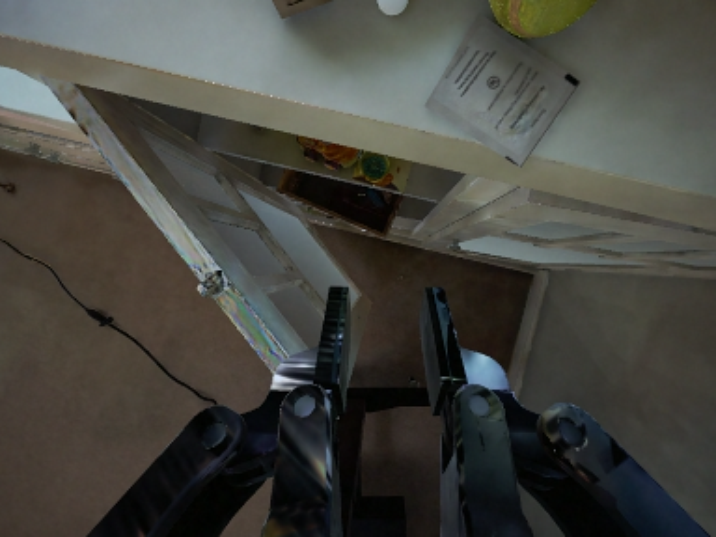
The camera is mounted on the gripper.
Prompt: Which of the spot at (401, 422) or the spot at (304, 112) is the shorter distance from the camera?
Response: the spot at (304, 112)

Prompt: Check whether the distance from the camera to the small flat packet at pixel (521, 110) exceeds 5 in.
Response: yes

Prompt: Estimate the camera's range to the spot at (411, 228).
Response: 45.6 in

Prompt: Distance from camera to the spot at (77, 299): does it exceed 140 in?
Response: no

Prompt: Compute the depth of the spot at (366, 77) in camera coordinates.
Response: 7.5 in

Prompt: Find the real distance, not the image one, between the spot at (411, 228) and the small flat packet at pixel (521, 110).
Response: 39.0 in

Prompt: Give an estimate of the distance between the spot at (77, 299) and the spot at (304, 112).
Response: 67.9 in

